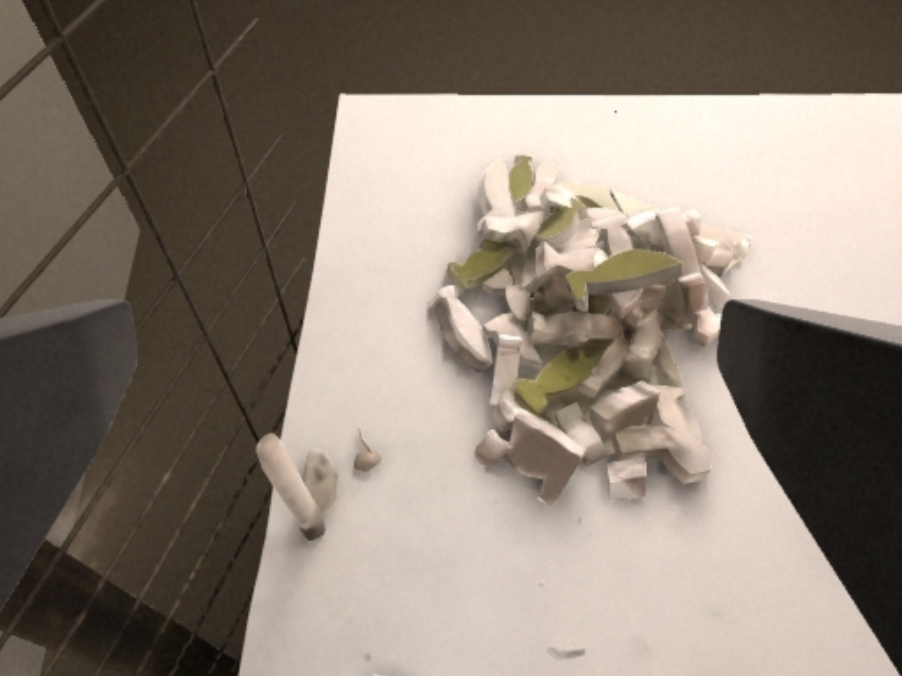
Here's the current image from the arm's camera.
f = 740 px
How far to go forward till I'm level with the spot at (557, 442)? 0.237 m
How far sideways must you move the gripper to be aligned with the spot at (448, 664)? right by 0.012 m
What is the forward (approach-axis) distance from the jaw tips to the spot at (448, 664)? 0.175 m
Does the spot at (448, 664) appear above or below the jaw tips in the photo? below
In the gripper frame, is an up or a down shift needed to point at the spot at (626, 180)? down
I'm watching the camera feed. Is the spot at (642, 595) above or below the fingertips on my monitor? below
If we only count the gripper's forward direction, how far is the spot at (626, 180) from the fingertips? 0.406 m
